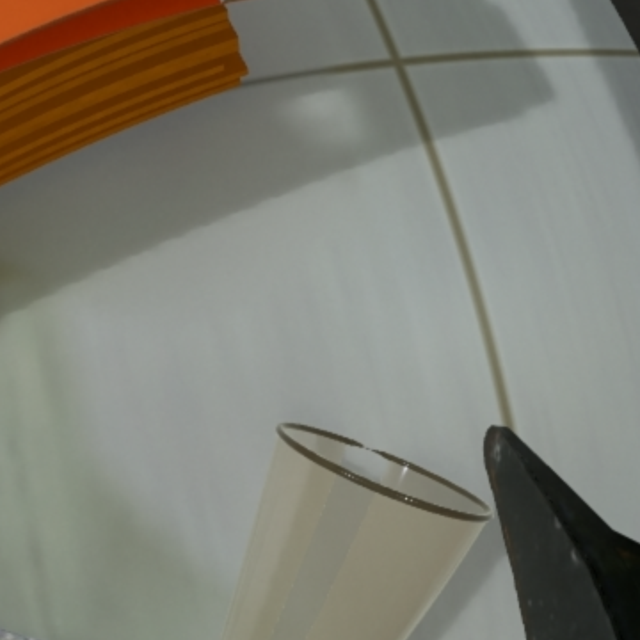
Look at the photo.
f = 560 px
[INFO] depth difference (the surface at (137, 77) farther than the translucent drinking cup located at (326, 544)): 33 mm.
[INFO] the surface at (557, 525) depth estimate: 65 mm.
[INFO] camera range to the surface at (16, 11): 113 mm.
